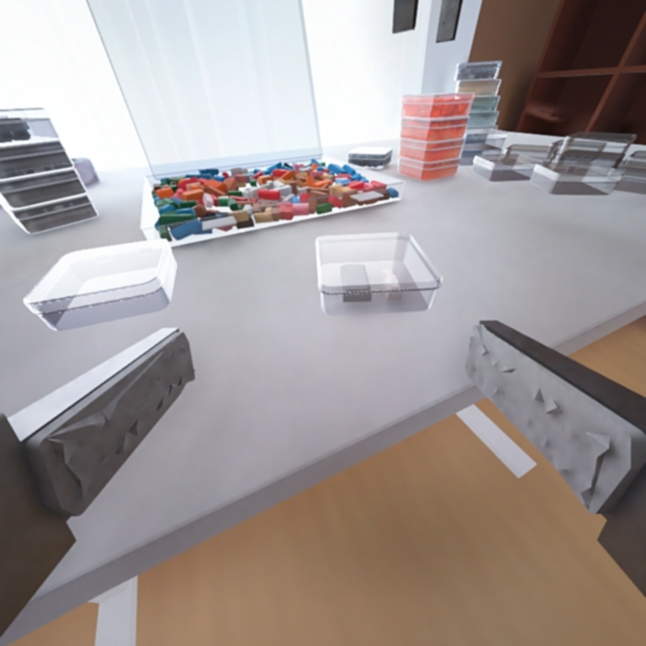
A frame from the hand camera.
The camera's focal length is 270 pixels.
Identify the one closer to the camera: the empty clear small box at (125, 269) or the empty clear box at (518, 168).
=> The empty clear small box.
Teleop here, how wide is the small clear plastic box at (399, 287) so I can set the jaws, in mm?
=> 56 millimeters.
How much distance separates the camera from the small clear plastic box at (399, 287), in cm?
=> 11.7 centimeters.
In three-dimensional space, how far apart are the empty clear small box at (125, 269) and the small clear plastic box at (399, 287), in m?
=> 0.136 meters.
